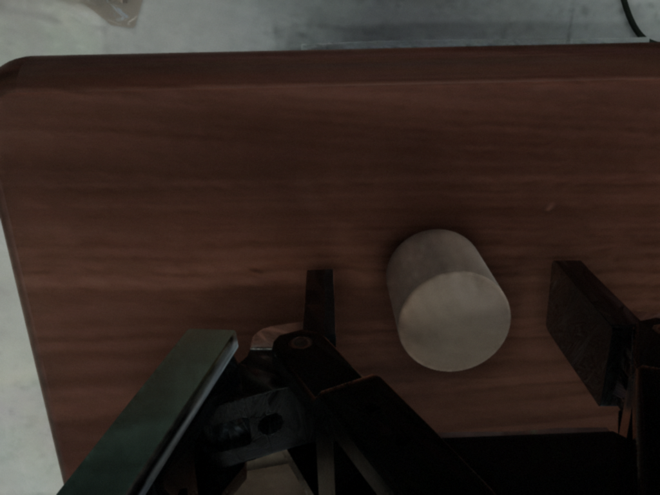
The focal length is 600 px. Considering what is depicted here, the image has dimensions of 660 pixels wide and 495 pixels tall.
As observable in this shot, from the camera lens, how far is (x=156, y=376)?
4.20 inches

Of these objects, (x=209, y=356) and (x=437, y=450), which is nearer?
(x=437, y=450)

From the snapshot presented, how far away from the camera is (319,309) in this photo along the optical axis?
0.142 m

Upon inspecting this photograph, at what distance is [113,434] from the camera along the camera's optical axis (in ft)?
0.302

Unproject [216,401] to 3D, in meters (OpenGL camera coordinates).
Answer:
(-0.021, -0.028, -0.110)

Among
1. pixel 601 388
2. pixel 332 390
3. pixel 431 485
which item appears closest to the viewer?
pixel 431 485

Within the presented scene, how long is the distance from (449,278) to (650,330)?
44 millimetres

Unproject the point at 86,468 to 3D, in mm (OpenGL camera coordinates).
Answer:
(-34, -31, -85)

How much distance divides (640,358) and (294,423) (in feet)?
0.221

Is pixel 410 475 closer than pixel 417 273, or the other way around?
pixel 410 475

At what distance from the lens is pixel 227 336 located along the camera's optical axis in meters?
0.119

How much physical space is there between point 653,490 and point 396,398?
3.7 centimetres

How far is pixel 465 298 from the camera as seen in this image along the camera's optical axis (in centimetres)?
14.9

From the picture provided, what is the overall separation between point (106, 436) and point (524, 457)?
0.211ft

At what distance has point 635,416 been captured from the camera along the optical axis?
93 mm

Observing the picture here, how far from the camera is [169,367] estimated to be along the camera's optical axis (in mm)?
109

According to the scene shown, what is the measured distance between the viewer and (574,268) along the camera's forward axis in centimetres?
15.7
